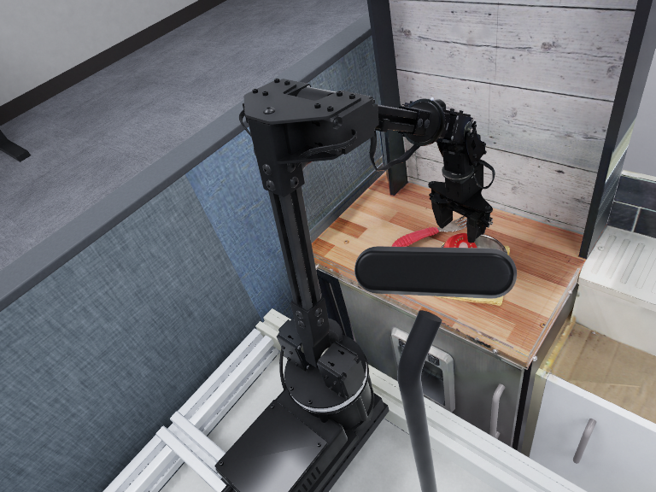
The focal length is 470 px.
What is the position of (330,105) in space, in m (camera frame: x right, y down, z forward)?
(0.002, -0.099, 0.332)

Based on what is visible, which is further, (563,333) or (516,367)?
(563,333)

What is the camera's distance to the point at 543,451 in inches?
33.77

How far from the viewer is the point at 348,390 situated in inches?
18.81

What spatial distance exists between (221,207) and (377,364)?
486 mm

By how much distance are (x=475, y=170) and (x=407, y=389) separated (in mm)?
403

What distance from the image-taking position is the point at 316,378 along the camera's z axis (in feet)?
1.698

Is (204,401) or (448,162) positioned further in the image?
(204,401)

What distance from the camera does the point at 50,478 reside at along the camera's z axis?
2.191 feet

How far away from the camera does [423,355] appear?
266mm

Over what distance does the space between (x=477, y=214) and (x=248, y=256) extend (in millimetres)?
396

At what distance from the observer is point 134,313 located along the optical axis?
681mm

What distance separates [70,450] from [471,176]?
0.681 metres

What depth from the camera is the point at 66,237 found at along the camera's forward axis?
591 millimetres

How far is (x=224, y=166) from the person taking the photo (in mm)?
714

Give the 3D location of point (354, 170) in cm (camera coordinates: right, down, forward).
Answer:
(5.4, -15.7, 97.4)

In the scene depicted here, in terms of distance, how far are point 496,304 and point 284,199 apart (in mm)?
424

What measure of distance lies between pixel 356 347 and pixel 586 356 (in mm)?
405

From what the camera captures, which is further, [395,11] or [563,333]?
[563,333]

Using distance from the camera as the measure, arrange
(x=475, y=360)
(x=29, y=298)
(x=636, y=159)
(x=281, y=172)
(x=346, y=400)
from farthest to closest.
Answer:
1. (x=636, y=159)
2. (x=475, y=360)
3. (x=29, y=298)
4. (x=346, y=400)
5. (x=281, y=172)

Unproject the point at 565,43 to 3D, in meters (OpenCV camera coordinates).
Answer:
(0.283, -0.241, 0.561)

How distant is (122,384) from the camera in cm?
70.8

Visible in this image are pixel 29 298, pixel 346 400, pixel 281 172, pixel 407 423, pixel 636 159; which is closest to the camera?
pixel 407 423
